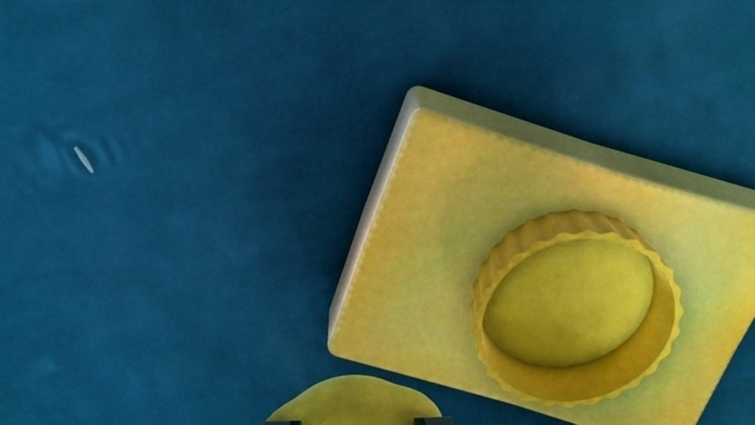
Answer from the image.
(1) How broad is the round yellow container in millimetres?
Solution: about 46 millimetres
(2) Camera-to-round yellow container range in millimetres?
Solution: about 199 millimetres
